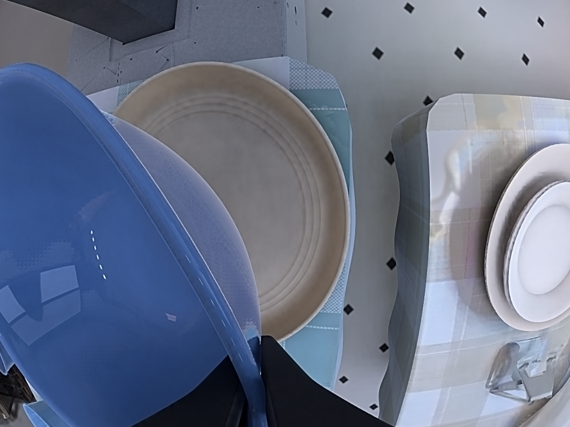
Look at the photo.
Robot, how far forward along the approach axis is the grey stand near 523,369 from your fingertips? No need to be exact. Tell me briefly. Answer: Roughly 8 cm ahead of the tips.
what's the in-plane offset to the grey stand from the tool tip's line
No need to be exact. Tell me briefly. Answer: Slide 29 cm to the right and 15 cm down.
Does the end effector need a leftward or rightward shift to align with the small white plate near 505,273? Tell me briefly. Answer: right
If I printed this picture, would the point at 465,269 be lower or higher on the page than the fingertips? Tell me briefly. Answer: The point at 465,269 is higher in the picture.
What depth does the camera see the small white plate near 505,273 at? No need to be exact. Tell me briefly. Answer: 18 cm or so.
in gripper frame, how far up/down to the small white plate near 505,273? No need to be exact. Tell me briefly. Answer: Move the gripper 4 cm down.
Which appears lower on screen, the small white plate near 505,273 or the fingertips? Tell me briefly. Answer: The fingertips are lower in the shot.
